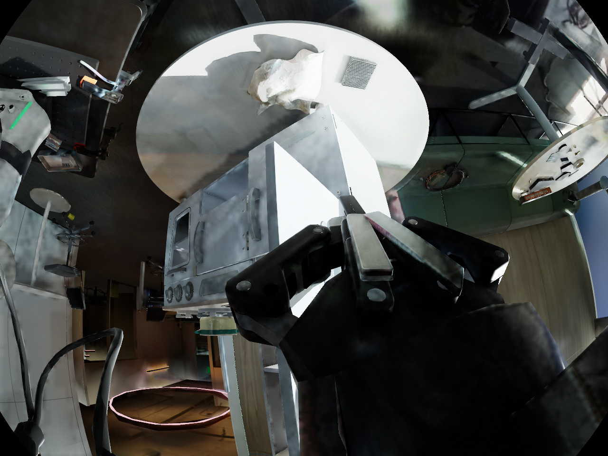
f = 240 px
1. how far do I still have to push forward to be even with the crumpled cloth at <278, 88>
Around 37.4 centimeters
2. on the wrist cam picture how far up or down is the crumpled cloth from where the fingers aim
Up: 10.8 centimeters
3. Determine the displacement, expressed in the gripper frame, that brings the fingertips to the surface at <270, 175>.
Left: 5.2 centimeters; up: 1.5 centimeters; forward: 3.2 centimeters
